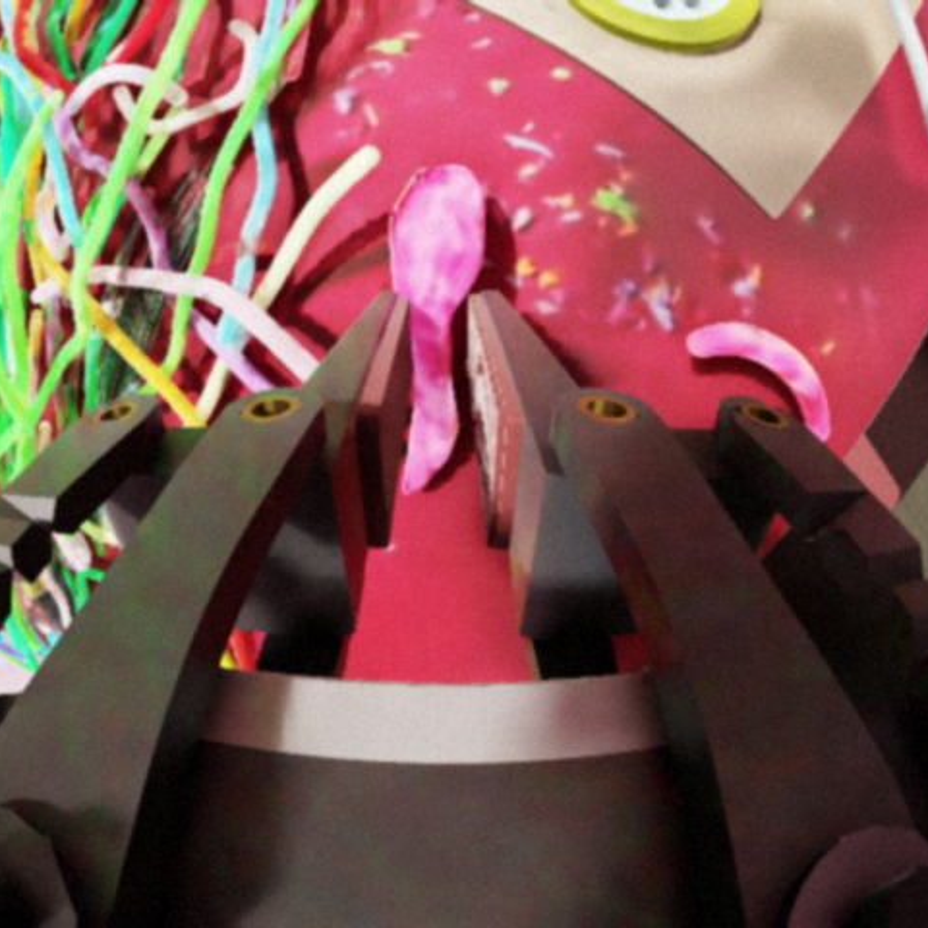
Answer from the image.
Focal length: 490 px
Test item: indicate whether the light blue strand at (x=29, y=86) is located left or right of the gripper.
Left
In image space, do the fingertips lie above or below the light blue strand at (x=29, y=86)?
Below
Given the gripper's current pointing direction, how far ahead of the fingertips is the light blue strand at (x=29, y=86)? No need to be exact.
Roughly 0.02 meters
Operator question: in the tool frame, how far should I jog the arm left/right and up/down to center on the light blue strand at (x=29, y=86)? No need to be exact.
Left 0.13 meters, up 0.09 meters
